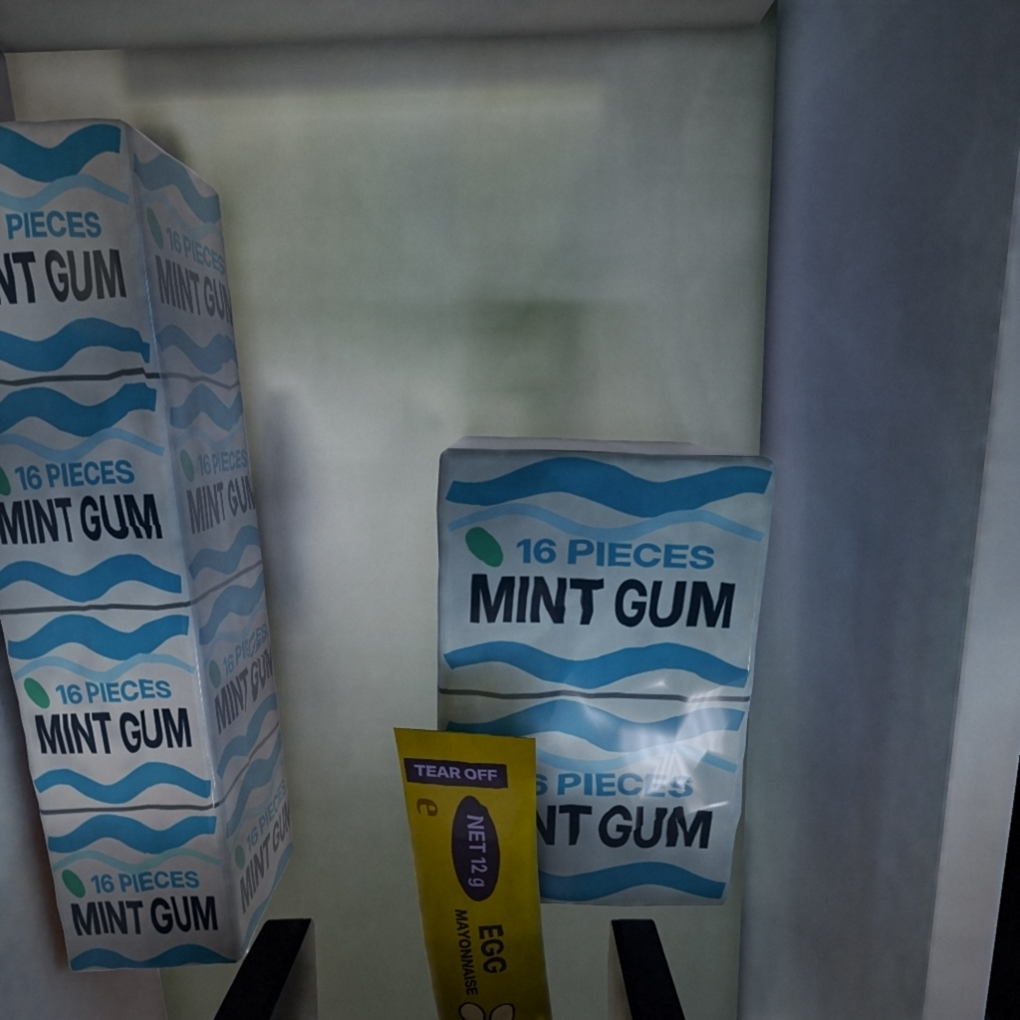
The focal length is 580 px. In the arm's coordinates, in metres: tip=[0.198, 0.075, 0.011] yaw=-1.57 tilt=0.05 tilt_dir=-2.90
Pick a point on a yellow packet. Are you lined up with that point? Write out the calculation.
Yellow packet: pixel (489, 796)
Spot straight below the gripper: (472, 824)
Gap right in the picture ≈ 0.004 m
Gap up in the picture ≈ 0.007 m
Picture right, in the arm's axes = (cos(yaw), sin(yaw)) = (cos(-1.57), sin(-1.57)) = (0.001, -1.000)
Picture up, in the arm's axes = (-sin(yaw), cos(yaw)) = (1.000, 0.001)
Move = gap right × picture right + gap up × picture up = 0.004 × (0.001, -1.000) + 0.007 × (1.000, 0.001) = (0.007, -0.004) m
New position = tip + move = (0.198, 0.075) + (0.007, -0.004) = (0.205, 0.071) m
Distance to move = √(0.007² + (-0.004)²) = 0.008 m
Lined up (within 0.02 m)? 0.008 < 0.02, so yes
